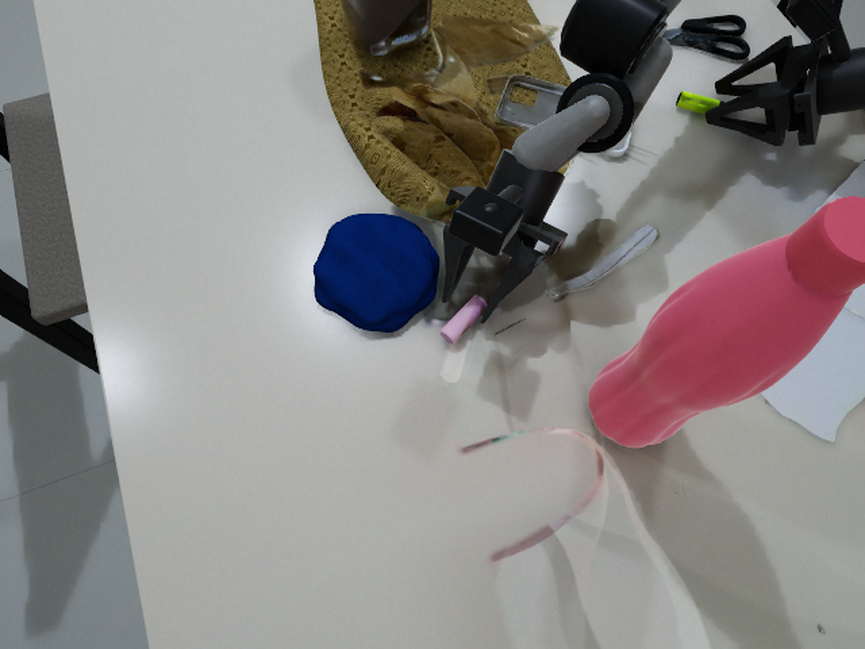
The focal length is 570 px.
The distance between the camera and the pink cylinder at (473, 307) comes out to twenty-one inches.
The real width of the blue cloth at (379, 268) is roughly five inches.
